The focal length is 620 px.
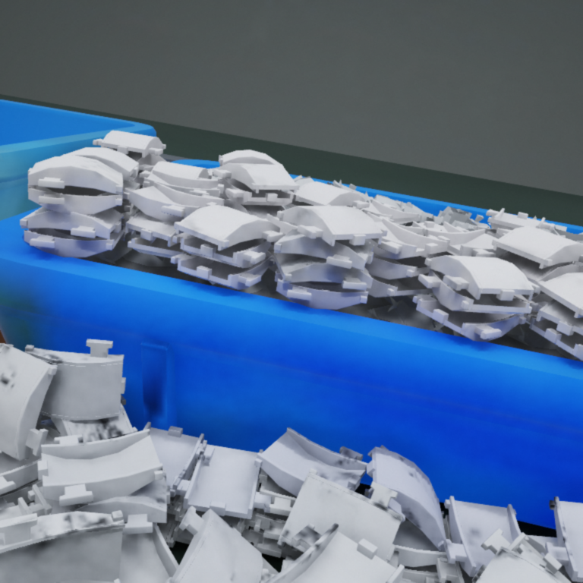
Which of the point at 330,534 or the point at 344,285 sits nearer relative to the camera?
the point at 330,534

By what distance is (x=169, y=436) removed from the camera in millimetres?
217

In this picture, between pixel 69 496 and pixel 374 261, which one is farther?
pixel 374 261

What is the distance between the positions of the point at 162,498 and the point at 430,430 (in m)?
0.09

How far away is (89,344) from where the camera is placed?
196 millimetres

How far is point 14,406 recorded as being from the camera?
184mm

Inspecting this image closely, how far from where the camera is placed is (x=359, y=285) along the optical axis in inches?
7.85

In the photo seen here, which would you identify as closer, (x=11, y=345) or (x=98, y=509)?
(x=98, y=509)

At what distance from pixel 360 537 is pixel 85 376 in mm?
96

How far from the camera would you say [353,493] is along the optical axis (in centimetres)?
17.6

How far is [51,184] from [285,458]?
0.385 ft

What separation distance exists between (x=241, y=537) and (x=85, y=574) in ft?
0.16

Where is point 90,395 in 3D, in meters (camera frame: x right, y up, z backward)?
(-0.064, -0.033, -0.198)

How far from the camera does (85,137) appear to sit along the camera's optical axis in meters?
0.44

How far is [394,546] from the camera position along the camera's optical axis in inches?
6.78

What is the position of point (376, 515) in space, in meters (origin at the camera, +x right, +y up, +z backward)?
(0.024, -0.063, -0.174)

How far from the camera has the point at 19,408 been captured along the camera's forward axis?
0.601ft
